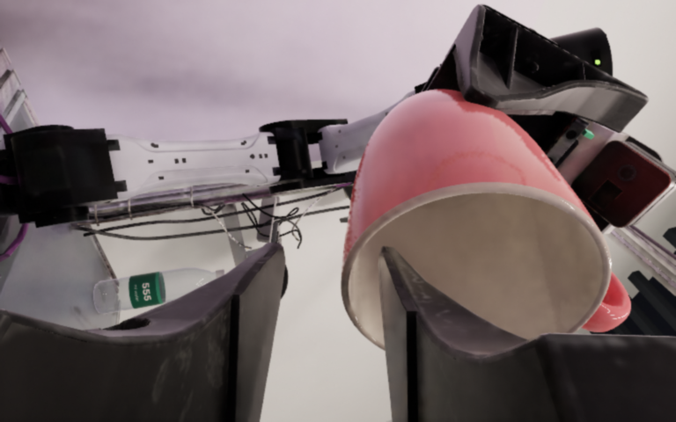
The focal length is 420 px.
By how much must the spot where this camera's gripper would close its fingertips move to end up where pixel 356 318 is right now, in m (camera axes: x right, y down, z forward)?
(0.009, 0.027, 0.001)

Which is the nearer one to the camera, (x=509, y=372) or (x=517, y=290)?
(x=509, y=372)

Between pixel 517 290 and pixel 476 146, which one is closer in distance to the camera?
pixel 476 146

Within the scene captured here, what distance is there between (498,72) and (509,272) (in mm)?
96

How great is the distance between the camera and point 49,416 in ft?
0.13

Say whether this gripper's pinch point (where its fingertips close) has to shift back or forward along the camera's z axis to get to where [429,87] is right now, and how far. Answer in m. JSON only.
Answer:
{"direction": "forward", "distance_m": 0.095}

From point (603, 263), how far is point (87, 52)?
0.71 metres

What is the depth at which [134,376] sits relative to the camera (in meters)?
0.06

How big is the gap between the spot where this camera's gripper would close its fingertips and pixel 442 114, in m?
0.06

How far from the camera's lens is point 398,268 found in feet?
0.39

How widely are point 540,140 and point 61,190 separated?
379mm

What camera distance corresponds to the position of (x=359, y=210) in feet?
0.44

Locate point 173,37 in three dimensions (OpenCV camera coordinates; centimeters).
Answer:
(-25.1, -26.6, 63.7)

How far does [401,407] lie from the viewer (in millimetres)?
99

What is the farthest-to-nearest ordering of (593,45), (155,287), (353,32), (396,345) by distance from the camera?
(155,287) > (353,32) > (593,45) > (396,345)

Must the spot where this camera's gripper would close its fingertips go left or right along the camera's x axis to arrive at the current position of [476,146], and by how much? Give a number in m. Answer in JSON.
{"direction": "right", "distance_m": 0.045}

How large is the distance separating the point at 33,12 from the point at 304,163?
0.42 m

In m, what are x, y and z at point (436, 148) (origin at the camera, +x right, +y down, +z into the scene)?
(0.031, -0.020, 0.130)

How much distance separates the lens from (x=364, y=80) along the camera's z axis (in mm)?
784

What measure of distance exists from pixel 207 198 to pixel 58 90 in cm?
27.6

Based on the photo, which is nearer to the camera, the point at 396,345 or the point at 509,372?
the point at 509,372

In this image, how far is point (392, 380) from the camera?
118 millimetres

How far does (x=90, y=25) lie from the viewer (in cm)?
59.5

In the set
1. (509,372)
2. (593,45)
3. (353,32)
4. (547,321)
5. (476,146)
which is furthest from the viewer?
(353,32)

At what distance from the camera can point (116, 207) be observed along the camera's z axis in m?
0.71

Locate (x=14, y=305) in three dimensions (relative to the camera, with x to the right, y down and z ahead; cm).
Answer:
(-38.1, 11.1, 49.1)
